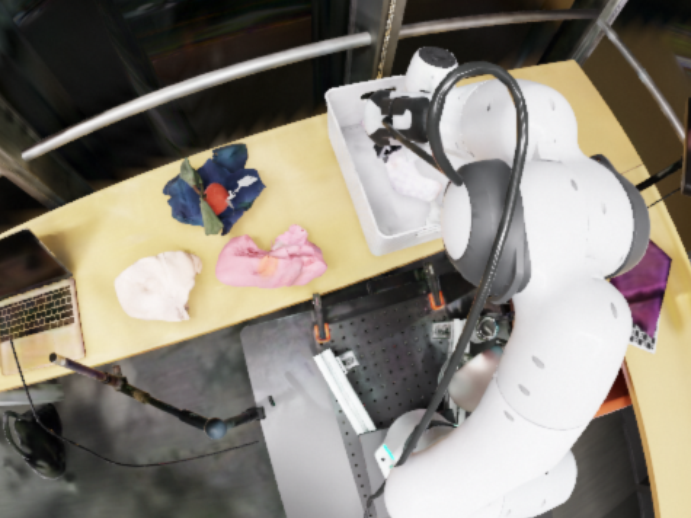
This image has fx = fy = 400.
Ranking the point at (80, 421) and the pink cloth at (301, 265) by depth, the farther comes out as the point at (80, 421).
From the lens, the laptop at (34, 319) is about 806mm away.
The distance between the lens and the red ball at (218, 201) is 851mm.
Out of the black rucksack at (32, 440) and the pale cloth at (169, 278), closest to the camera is the pale cloth.
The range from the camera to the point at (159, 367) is 1517mm.
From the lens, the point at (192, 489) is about 1386mm away.
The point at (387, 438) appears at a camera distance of 735mm.
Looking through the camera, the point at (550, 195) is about 284mm away.
